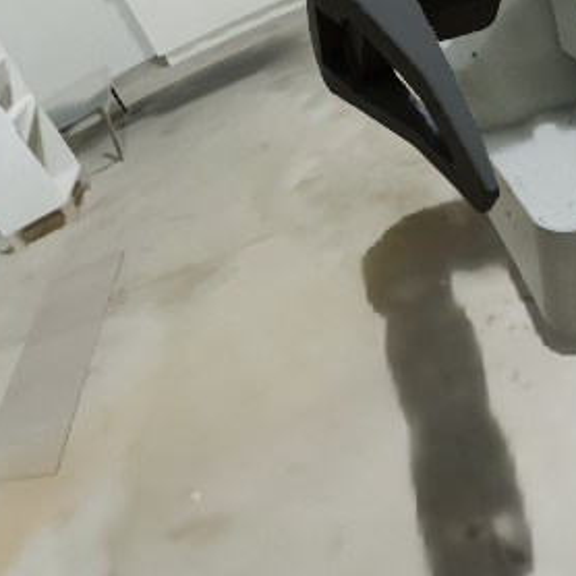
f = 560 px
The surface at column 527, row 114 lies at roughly 80.0cm from the camera.
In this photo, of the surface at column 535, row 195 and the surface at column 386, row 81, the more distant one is the surface at column 535, row 195.
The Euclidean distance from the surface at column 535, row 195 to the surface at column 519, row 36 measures 25.6cm.
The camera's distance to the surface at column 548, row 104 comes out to 78.8cm.
